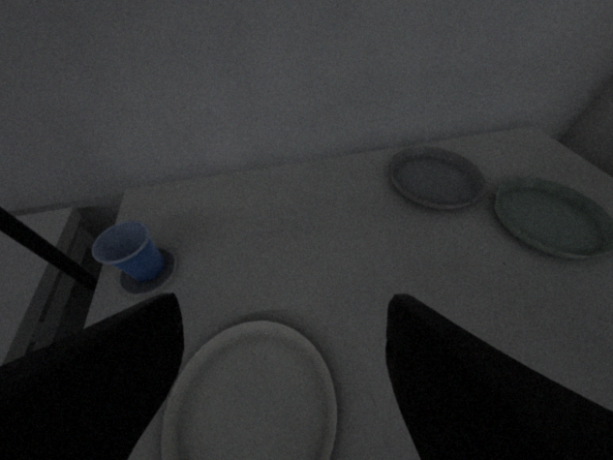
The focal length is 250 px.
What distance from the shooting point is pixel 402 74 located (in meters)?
0.48

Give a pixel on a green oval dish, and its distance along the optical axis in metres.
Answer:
[551,204], 0.480 metres

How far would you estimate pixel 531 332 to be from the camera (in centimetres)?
34.0

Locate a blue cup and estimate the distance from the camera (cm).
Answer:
(112,243), 36.1 cm

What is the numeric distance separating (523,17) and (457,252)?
44.0 centimetres

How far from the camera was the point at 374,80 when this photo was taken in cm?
47.6

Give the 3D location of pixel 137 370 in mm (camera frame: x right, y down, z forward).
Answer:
(-37, 31, 56)

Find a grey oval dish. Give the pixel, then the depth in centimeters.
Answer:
[436,187], 51.3 centimeters

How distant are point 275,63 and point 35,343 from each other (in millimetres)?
568

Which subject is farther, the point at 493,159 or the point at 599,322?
the point at 493,159

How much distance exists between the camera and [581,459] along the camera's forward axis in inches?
0.95

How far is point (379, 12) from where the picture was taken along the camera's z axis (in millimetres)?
395

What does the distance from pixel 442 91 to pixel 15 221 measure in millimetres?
712

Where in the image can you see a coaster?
(163, 279)

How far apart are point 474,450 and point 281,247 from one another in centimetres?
39.7

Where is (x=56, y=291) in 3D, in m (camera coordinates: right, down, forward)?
(-0.423, 0.105, 0.427)

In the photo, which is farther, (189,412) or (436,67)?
(436,67)

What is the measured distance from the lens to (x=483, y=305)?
364 millimetres

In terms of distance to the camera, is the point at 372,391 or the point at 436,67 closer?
the point at 372,391

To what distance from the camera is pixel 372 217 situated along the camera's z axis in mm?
470

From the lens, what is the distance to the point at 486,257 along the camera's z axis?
1.359 ft
